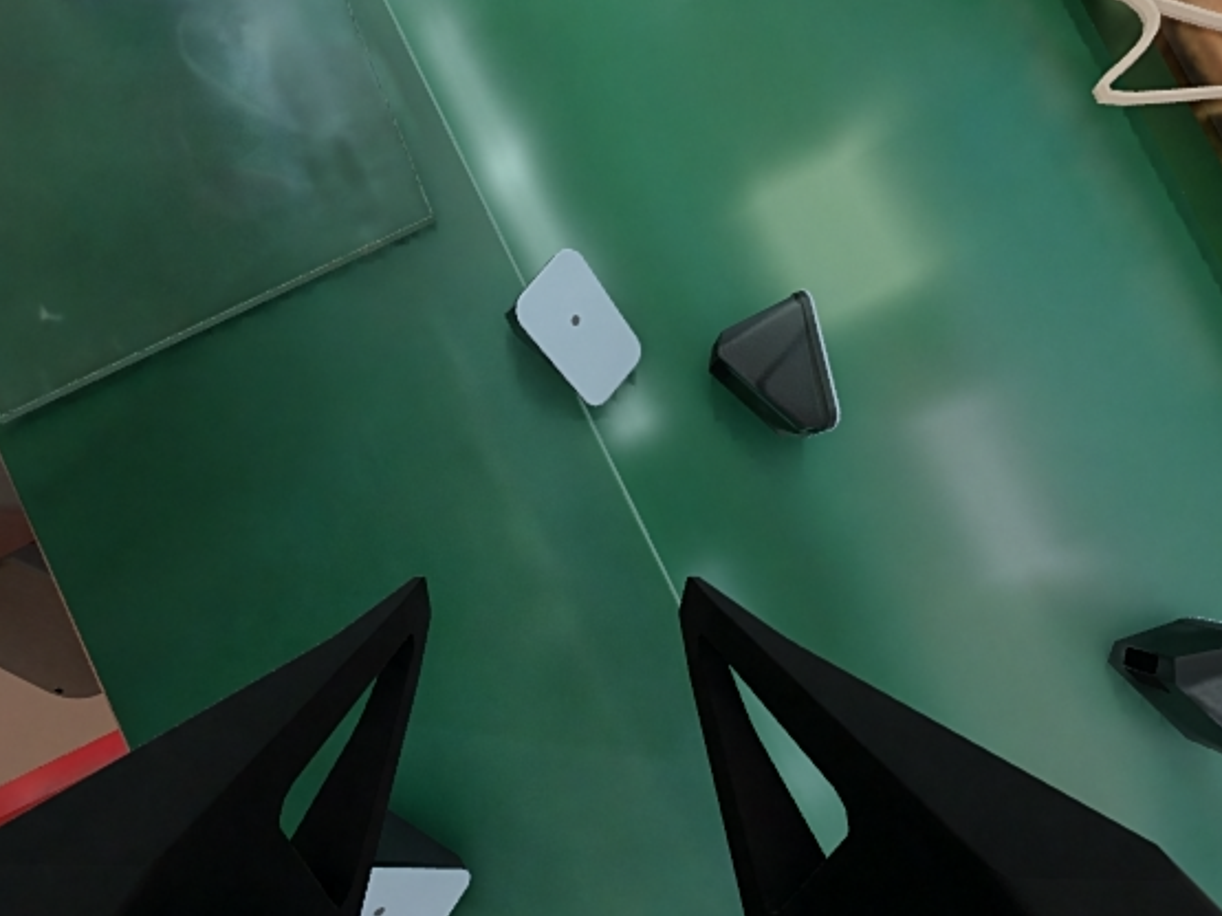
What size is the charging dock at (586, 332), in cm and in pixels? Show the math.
Physical size ~ 7.0 cm
Endpoints: (533, 281), (629, 374)
Apparent size = sqrt((629 - 533)**2 + (374 - 281)**2) = 134 px
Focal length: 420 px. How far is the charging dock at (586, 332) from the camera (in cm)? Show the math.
Distance from the camera = focal length * physical size / apparent size = 420 * 7.0 / 134 = 21.9 cm
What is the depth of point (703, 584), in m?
0.102
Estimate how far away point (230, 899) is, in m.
0.047
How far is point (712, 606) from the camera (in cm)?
9.3
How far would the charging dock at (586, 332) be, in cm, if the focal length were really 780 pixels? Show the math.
Distance from the camera = focal length * physical size / apparent size = 780 * 7.0 / 134 = 40.7 cm
